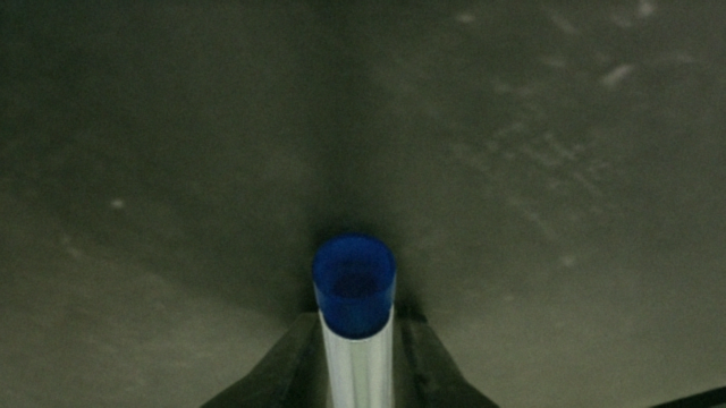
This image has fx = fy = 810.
Q1. Please give distance of pixel (119, 65) from the test tube near (371, 364). Answer in m.
A1. 0.067

Q2. the test tube near (371, 364) vs pixel (597, 30), which is further away
A2. test tube near (371, 364)

Q3. Is pixel (627, 129) out past 0.04 metres from the camera?
A3. yes

